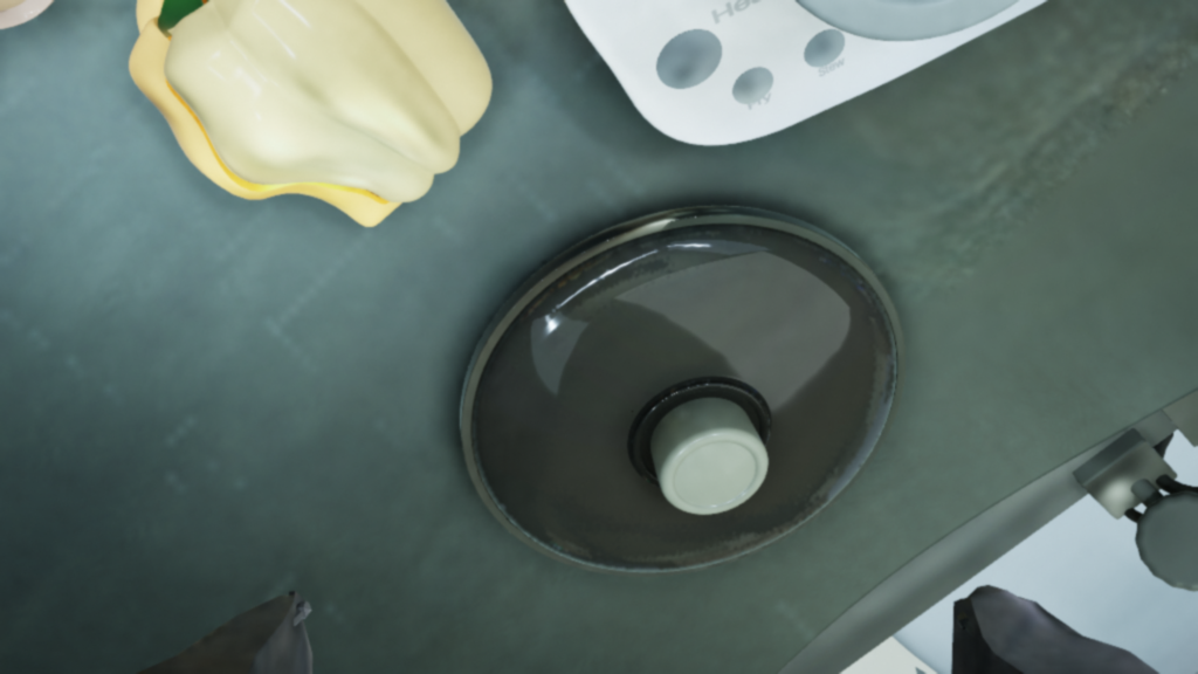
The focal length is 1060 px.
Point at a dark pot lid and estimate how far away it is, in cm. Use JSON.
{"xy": [676, 460], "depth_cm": 24.4}
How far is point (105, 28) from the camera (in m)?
0.199
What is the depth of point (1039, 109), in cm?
24.4
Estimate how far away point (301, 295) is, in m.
0.238
